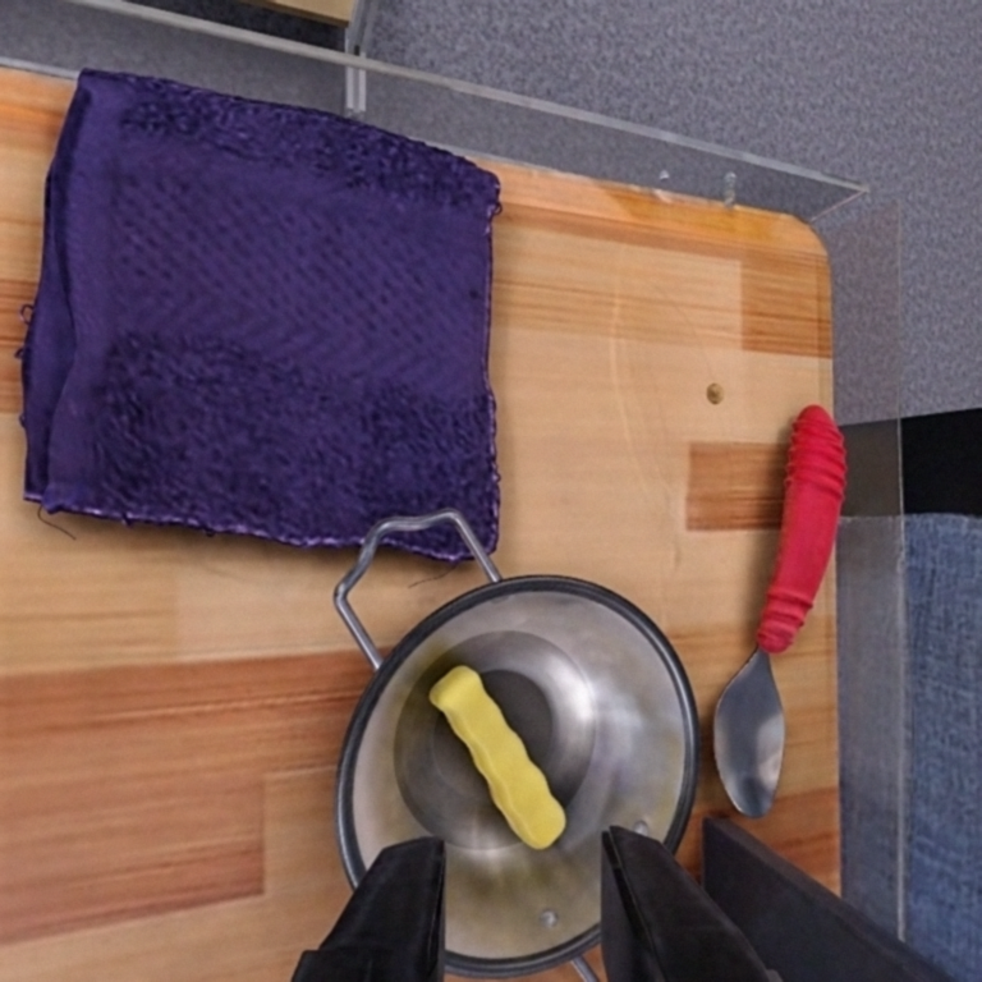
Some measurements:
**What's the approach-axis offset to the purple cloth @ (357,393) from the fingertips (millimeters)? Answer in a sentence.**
The remaining forward travel before the fingers are even with the purple cloth @ (357,393) is 43 millimeters.

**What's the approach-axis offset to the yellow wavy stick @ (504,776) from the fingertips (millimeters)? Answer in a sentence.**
The remaining forward travel before the fingers are even with the yellow wavy stick @ (504,776) is 49 millimeters.

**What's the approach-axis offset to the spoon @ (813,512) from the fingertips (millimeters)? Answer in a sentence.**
The remaining forward travel before the fingers are even with the spoon @ (813,512) is 89 millimeters.

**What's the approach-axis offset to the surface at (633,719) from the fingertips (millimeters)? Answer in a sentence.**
The remaining forward travel before the fingers are even with the surface at (633,719) is 66 millimeters.

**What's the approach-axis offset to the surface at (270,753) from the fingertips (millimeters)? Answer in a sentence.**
The remaining forward travel before the fingers are even with the surface at (270,753) is 44 millimeters.

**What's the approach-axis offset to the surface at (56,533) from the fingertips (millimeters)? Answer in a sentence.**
The remaining forward travel before the fingers are even with the surface at (56,533) is 29 millimeters.

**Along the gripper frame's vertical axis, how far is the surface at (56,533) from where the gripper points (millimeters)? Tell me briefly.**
Move the gripper 64 millimeters up.

